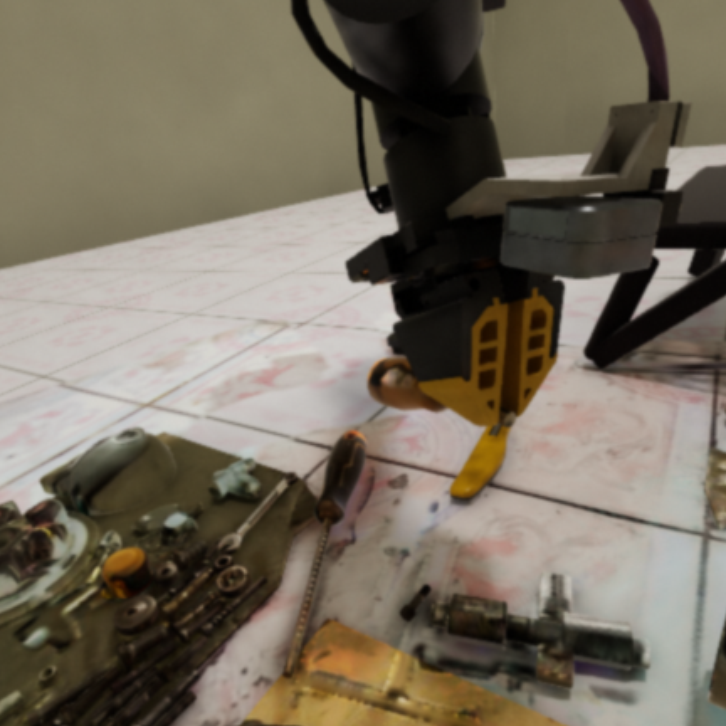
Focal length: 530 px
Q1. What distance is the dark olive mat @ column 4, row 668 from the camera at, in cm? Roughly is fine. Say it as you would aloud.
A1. thirty-two centimetres

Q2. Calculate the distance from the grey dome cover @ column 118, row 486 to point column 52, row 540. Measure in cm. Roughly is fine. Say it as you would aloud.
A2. eight centimetres

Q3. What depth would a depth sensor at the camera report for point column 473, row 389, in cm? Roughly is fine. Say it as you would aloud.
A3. twenty-five centimetres

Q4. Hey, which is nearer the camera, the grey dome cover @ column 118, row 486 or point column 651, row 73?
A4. point column 651, row 73

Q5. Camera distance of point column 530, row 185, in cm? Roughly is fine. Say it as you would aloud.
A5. nineteen centimetres

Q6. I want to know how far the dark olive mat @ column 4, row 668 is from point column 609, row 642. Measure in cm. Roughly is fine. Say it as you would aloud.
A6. thirty-six centimetres

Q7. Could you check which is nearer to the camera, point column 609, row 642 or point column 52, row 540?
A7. point column 609, row 642

